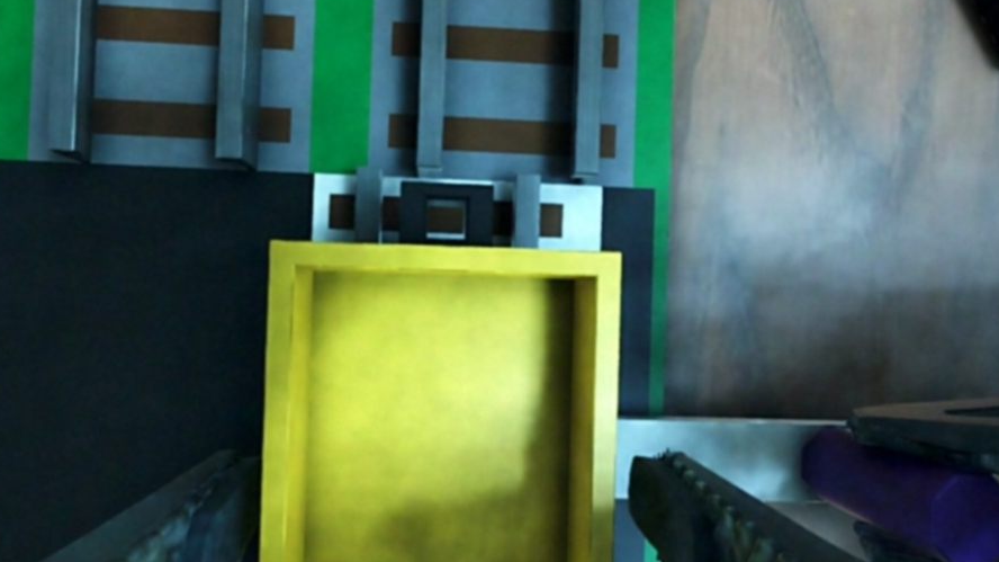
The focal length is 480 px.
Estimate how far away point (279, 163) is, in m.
0.124
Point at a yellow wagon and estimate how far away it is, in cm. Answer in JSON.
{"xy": [484, 499], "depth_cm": 8.8}
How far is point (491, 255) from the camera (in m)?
0.077
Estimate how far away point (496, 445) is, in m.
0.089
